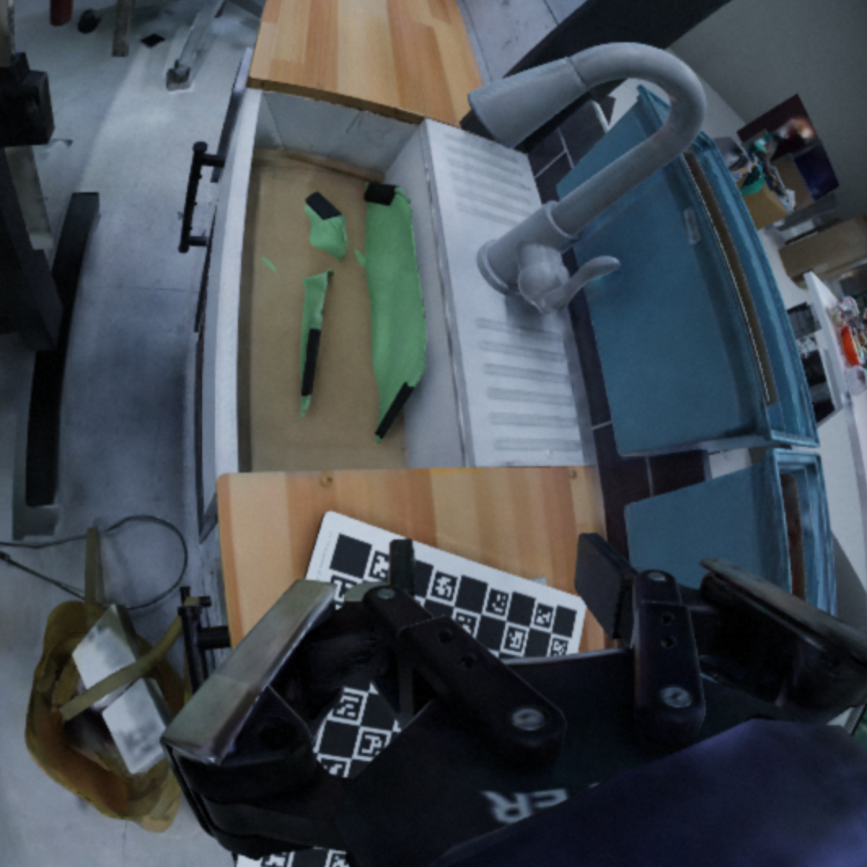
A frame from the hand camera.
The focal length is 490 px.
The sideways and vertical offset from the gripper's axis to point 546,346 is 82 mm to the right and 82 mm up.
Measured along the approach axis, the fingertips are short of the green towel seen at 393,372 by 244 mm.
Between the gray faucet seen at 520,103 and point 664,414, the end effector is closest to point 664,414.
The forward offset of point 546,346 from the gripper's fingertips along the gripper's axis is 229 mm.
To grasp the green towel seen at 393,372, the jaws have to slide left.
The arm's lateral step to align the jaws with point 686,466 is 160 mm to the right.
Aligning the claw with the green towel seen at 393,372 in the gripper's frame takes 40 mm to the left and 59 mm up.
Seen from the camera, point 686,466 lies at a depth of 309 mm.
